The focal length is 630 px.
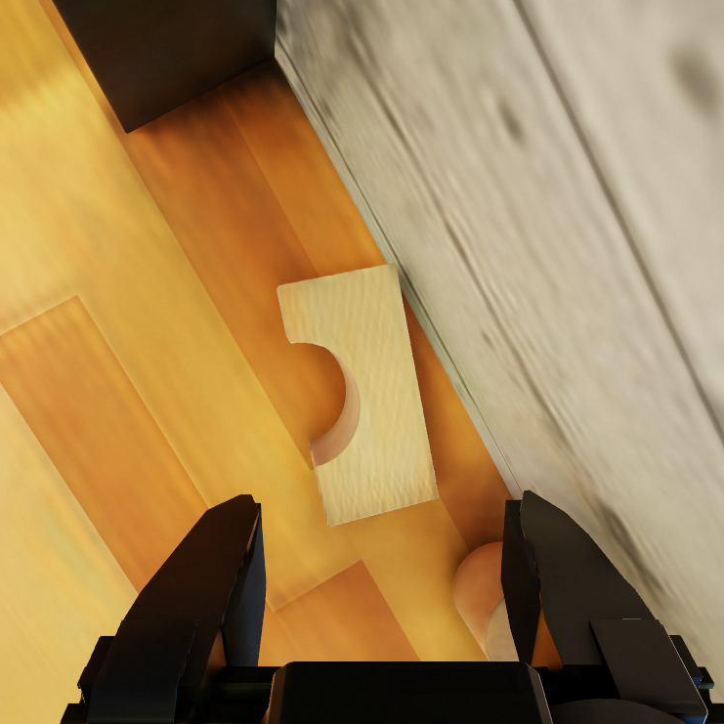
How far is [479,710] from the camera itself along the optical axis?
0.062m

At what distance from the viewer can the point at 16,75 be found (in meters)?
0.164

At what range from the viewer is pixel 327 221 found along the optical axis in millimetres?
180

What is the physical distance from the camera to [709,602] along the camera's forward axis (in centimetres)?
9.8

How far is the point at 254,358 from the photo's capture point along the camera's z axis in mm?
180

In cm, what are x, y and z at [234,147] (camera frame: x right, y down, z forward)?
(-3.5, -5.9, 17.4)

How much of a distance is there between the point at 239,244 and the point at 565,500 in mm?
108

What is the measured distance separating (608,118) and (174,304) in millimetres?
139

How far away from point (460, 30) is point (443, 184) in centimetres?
3.4

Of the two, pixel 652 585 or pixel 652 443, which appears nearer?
pixel 652 443

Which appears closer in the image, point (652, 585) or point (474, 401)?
point (652, 585)

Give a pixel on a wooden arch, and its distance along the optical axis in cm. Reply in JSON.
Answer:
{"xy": [365, 311], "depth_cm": 15.4}

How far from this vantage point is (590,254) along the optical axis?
0.075 meters

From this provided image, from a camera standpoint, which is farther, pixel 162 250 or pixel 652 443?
pixel 162 250

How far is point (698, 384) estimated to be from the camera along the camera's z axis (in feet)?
0.225

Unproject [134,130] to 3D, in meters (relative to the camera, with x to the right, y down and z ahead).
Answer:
(-0.061, -0.062, 0.170)

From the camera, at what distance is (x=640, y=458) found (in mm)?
93

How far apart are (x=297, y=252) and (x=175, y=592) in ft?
0.334
